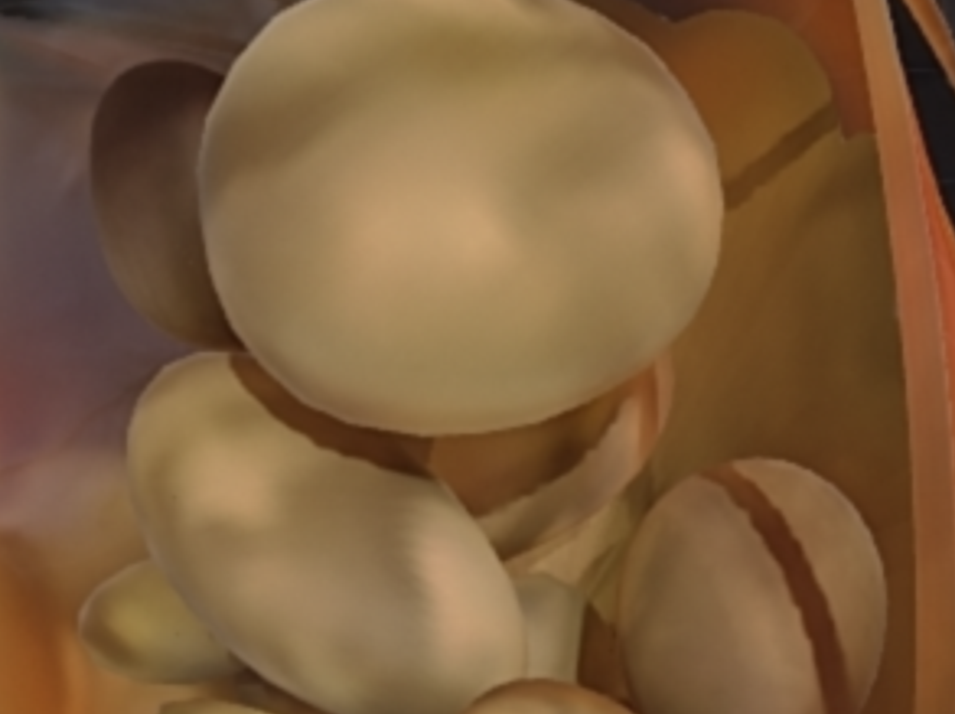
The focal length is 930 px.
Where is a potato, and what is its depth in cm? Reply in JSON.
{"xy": [343, 598], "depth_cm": 13.0}
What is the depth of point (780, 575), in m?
0.13
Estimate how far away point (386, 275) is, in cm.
10.7
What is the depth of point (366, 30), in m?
0.11
